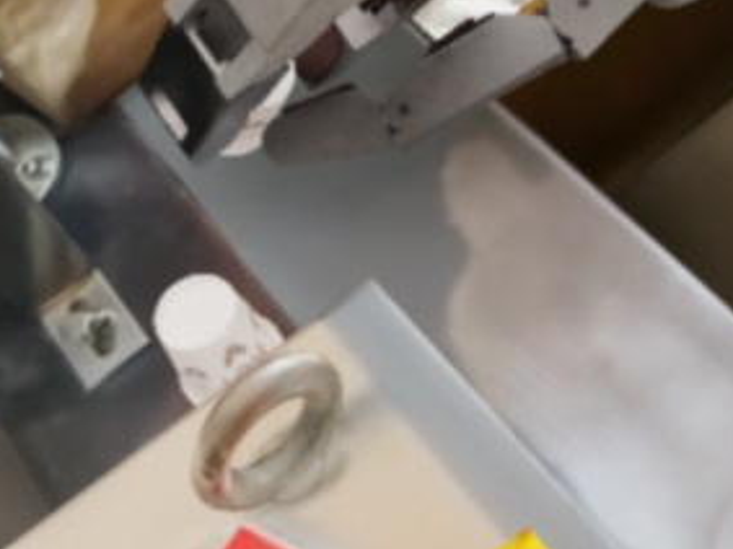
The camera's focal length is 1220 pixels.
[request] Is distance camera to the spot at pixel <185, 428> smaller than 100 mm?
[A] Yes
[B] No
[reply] [B]
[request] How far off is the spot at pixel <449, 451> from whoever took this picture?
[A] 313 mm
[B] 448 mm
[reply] [A]
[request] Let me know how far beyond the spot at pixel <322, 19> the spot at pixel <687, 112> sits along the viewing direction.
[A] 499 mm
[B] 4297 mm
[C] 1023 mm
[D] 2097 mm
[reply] [C]
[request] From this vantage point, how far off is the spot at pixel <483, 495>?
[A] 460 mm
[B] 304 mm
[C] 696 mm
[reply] [B]
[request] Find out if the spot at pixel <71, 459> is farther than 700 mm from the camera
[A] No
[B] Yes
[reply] [A]
